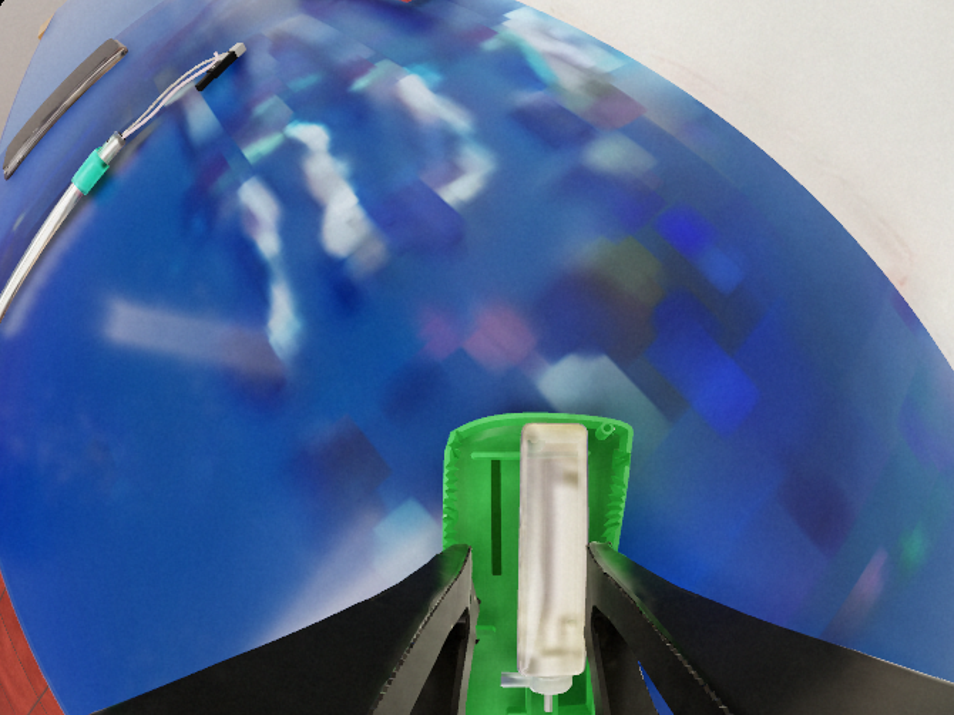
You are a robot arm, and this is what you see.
**Question:** Could you tell me how far to the left or right the metal tube seen at (90,174) is from the fingers? Reply in plain English.
**Answer:** From here, 228 mm left.

**Question:** From the wrist camera view, how far is the translucent gas tank seen at (558,489) from the fingertips? Reply in plain English.
**Answer:** Roughly 18 mm.

**Question:** To aim straight at the metal tube seen at (90,174), how far up or down in the gripper's frame should the gripper travel? Reply in plain English.
**Answer:** Approximately 132 mm up.

**Question:** Please estimate how far the metal tube seen at (90,174) lies ahead of the gripper tips along its pointing axis. Reply in plain English.
**Answer:** Approximately 76 mm.

